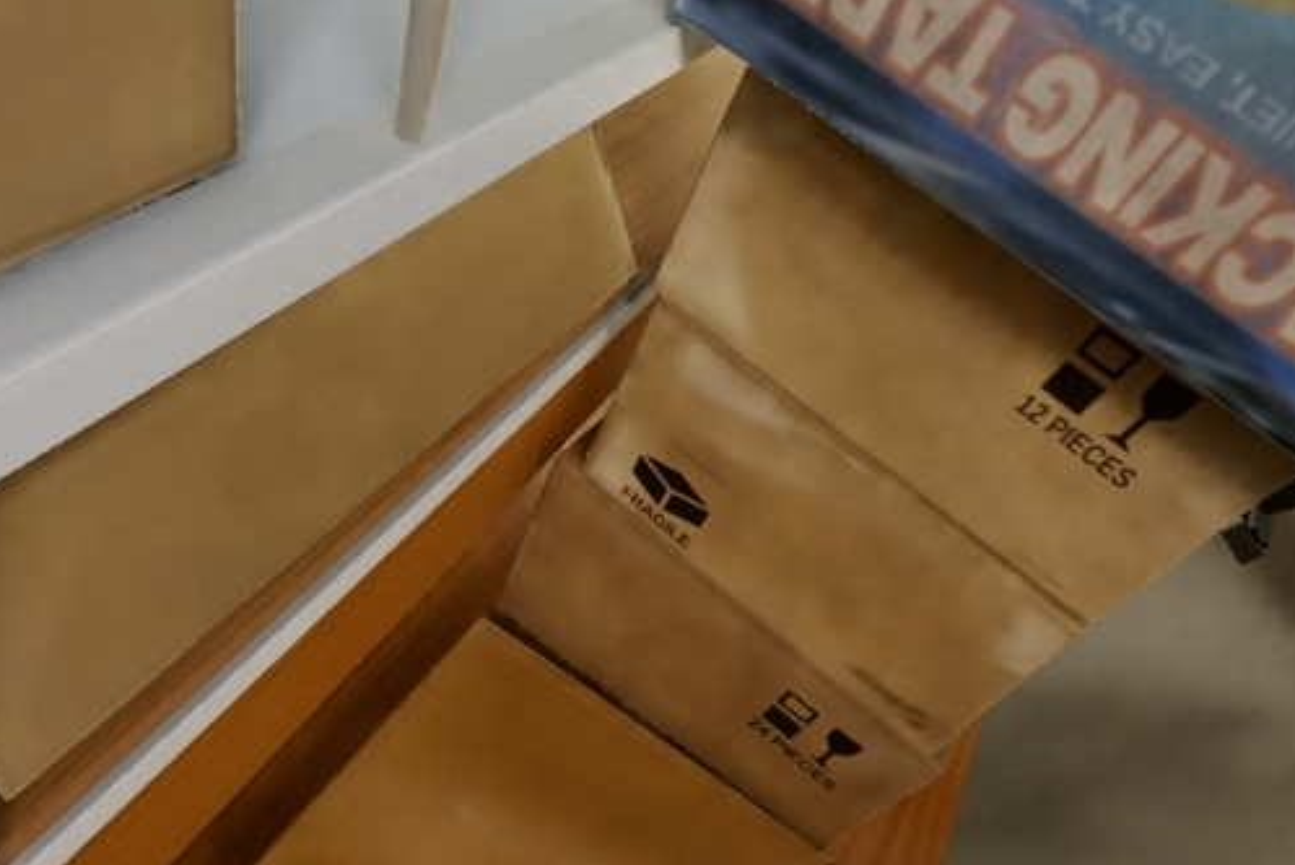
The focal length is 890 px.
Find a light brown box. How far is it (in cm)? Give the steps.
Pixel: (831, 523)
Edge pixels: (616, 389), (1009, 691)
Size in the image = √((1009 − 616)² + (691 − 389)²) = 496 px
Real size ≈ 30.0 cm
Depth = focal length × real size / size in the image = 890 × 30.0 / 496 = 53.8 cm
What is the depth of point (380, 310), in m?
0.372
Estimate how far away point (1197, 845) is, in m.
1.489
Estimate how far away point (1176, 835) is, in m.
1.495
